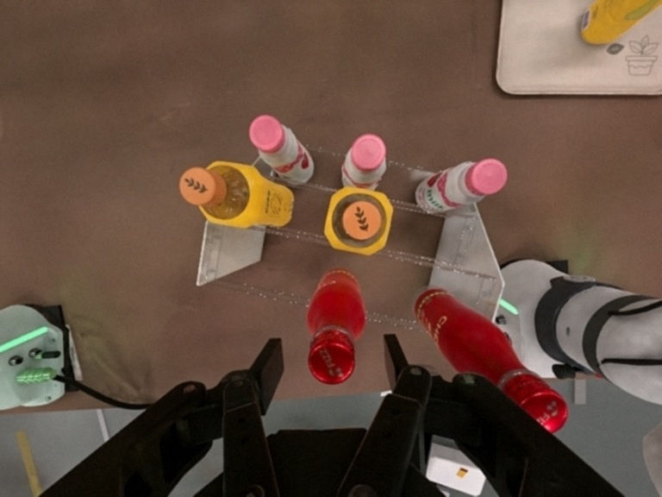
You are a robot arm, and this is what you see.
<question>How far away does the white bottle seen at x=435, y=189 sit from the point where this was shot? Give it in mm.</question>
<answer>It's 382 millimetres away.</answer>
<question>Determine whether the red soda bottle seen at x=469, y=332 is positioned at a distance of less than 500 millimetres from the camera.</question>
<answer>yes</answer>
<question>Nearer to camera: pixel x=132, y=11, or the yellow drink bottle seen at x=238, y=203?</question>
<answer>The closer one is the yellow drink bottle seen at x=238, y=203.</answer>
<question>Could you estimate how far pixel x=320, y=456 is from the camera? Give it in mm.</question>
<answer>About 72 millimetres from the camera.</answer>
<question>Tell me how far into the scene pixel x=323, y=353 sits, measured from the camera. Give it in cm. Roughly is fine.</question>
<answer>It's 14 centimetres away.</answer>
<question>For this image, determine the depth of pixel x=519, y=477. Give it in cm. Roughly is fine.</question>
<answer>It's about 8 centimetres away.</answer>
